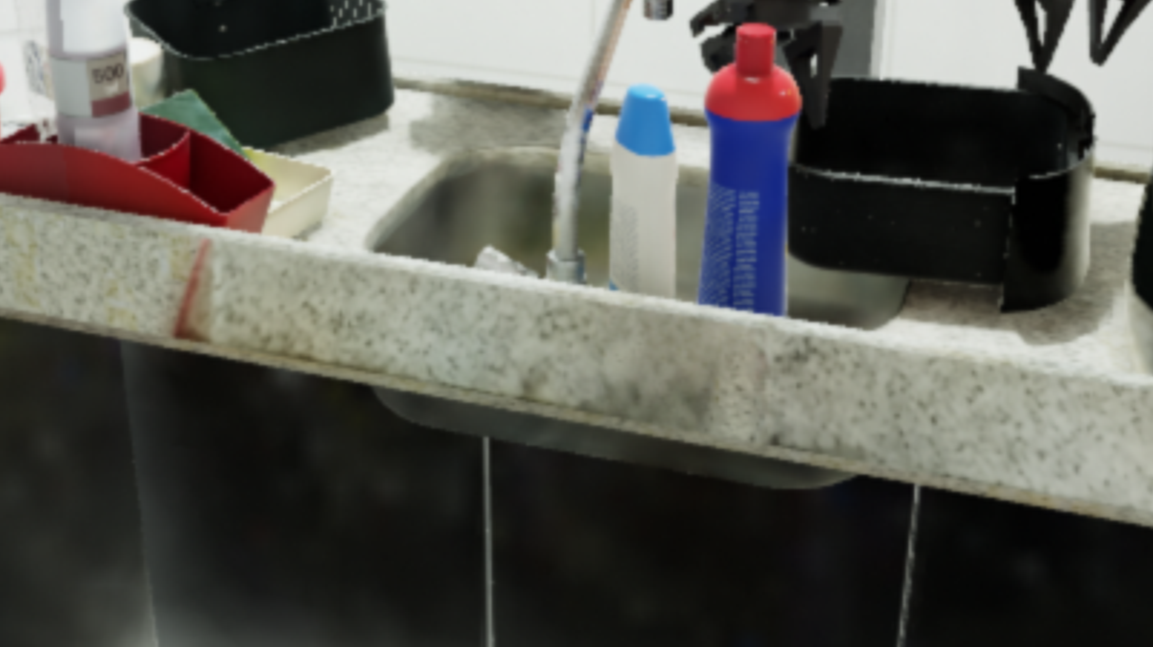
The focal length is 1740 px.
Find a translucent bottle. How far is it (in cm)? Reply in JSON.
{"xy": [93, 79], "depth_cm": 121.8}
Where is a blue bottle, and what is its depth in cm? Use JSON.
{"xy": [746, 199], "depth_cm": 118.0}
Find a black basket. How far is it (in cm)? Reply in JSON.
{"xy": [286, 44], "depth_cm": 153.3}
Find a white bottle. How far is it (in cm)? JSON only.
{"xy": [636, 219], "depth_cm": 115.5}
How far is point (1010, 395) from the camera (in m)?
1.067
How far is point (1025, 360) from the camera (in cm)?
104.5
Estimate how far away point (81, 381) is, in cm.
185.5
